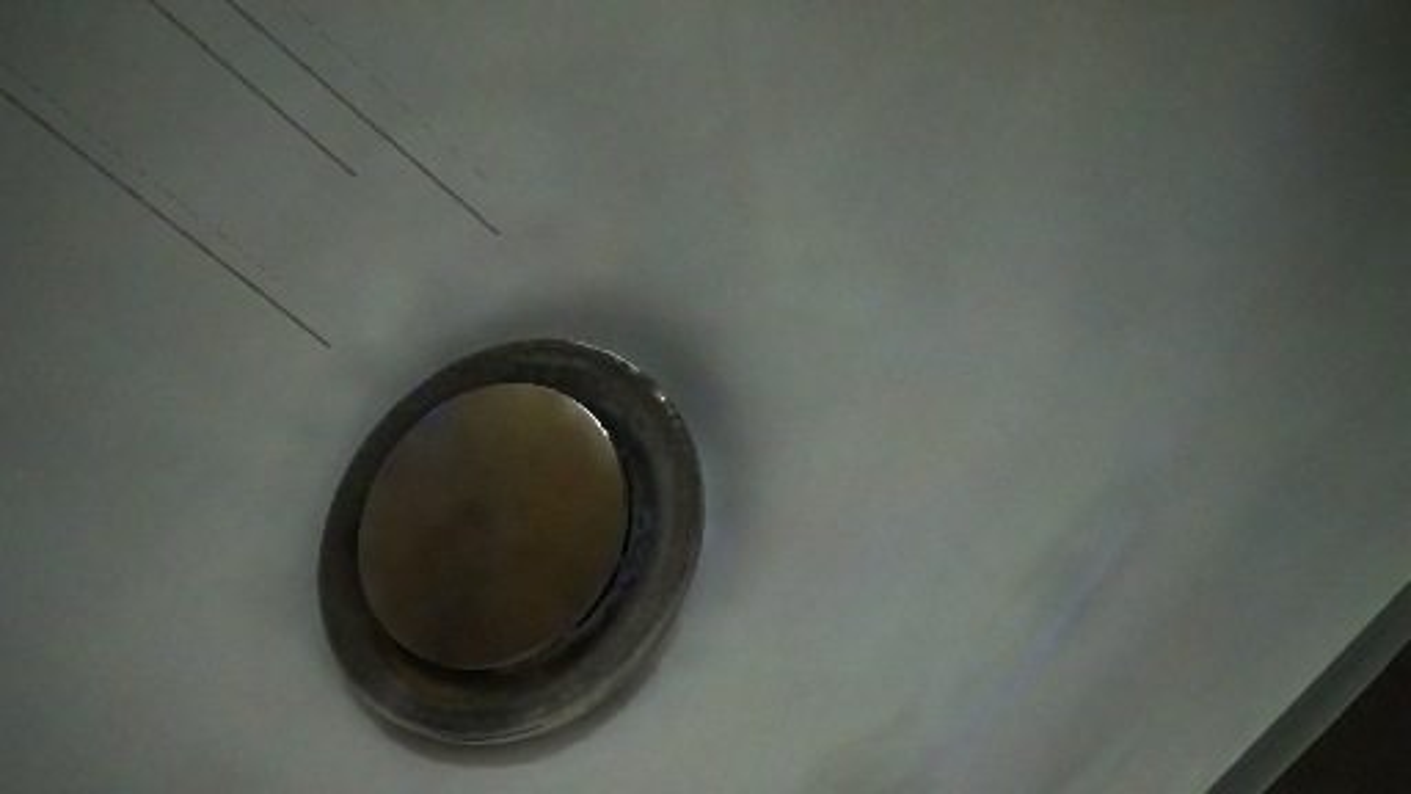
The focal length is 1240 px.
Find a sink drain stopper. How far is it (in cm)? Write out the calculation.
Pixel: (436, 566)
Endpoints: (493, 385), (493, 666)
Size in the image = 666 − 385 = 281 px
True size ≈ 3.8 cm
Depth = focal length × true size ÷ size in the image = 1240 × 3.8 ÷ 281 = 16.8 cm
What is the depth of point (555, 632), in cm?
15.3
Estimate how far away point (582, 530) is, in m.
0.156
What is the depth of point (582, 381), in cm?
17.3
